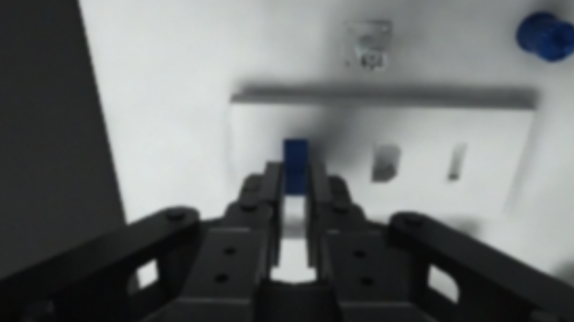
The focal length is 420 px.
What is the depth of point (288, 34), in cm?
15.2
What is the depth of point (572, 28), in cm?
13.7
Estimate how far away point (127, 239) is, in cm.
9.6
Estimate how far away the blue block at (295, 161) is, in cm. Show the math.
Actual size ≈ 2.2 cm
Opposite edges: (295, 139), (295, 196)
Apparent size = 196 - 139 = 57 px
Distance from the camera = focal length × actual size / apparent size = 420 × 2.2 / 57 = 16.2 cm
